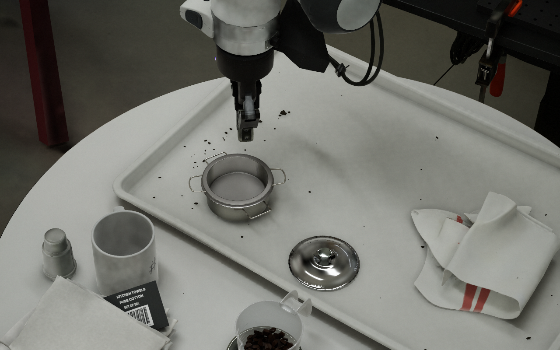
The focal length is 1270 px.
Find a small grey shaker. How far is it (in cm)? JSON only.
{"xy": [63, 262], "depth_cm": 166.5}
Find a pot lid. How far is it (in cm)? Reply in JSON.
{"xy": [338, 265], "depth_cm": 169.3}
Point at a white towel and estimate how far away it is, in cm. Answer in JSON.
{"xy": [487, 270], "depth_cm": 165.1}
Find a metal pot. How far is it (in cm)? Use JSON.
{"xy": [239, 175], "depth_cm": 180.4}
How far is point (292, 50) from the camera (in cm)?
161.0
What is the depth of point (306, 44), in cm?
161.2
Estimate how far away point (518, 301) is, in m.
1.613
